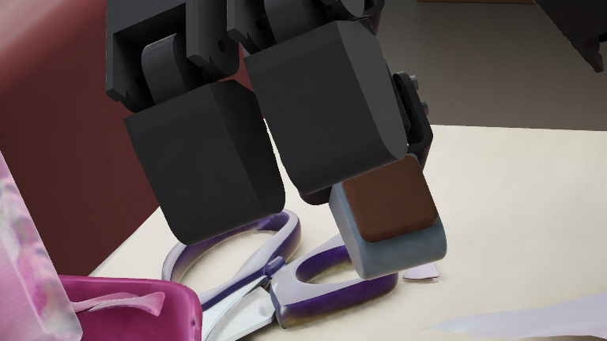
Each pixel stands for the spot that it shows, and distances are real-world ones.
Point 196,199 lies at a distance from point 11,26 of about 1.071 m.
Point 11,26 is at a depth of 1.499 m.
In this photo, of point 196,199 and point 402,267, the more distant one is point 402,267.
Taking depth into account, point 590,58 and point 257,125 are 0.099 m apart.
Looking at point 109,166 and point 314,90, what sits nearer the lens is point 314,90.
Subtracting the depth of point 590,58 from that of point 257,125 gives -0.069 m.
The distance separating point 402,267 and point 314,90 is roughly 0.144 m.
